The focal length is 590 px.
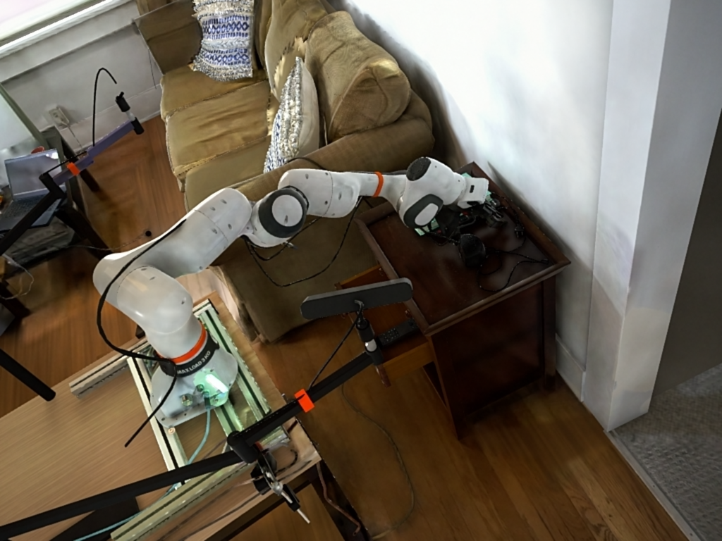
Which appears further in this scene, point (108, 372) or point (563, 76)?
point (108, 372)

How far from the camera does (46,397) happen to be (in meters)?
1.571

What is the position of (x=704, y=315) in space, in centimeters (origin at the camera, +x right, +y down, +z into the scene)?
(120.4, 16.0, 207.9)

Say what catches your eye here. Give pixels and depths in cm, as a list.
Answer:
- black alarm clock [468,251]: 160.3 cm
- throw pillow [301,106]: 212.6 cm

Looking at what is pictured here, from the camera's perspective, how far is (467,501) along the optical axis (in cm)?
186.3

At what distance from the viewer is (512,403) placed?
204.0 cm

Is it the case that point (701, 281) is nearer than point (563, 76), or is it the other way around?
point (563, 76)

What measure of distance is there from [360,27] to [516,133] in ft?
4.319

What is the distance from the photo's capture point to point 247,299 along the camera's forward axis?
2201mm

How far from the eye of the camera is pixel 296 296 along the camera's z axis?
2302mm

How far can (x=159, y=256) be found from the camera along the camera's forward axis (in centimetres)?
122.2

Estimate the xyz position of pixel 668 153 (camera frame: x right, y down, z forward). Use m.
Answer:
(0.570, -0.217, 1.097)

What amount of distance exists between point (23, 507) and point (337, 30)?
1.855 meters

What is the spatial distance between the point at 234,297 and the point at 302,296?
27.4 cm

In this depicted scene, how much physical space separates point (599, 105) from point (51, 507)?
1.487m

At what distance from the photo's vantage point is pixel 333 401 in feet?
7.265

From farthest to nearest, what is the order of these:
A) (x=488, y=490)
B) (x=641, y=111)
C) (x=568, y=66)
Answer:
(x=488, y=490) > (x=568, y=66) > (x=641, y=111)

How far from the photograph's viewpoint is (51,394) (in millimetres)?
1577
